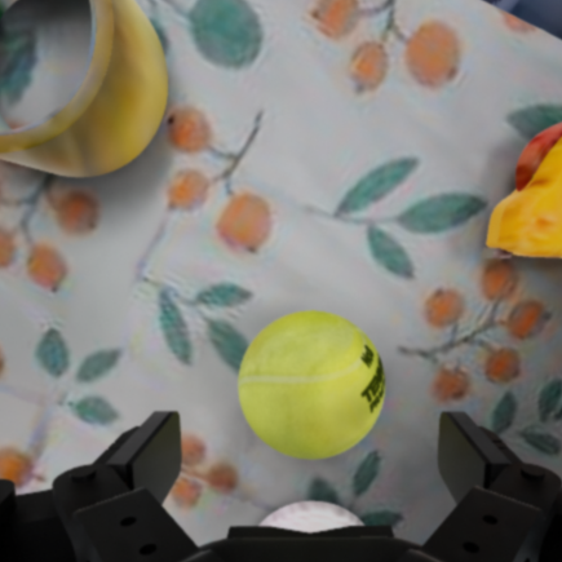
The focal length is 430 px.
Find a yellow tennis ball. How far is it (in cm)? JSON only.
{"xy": [310, 403], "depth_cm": 16.7}
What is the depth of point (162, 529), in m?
0.07
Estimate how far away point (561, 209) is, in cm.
19.0
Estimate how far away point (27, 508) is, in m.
0.09
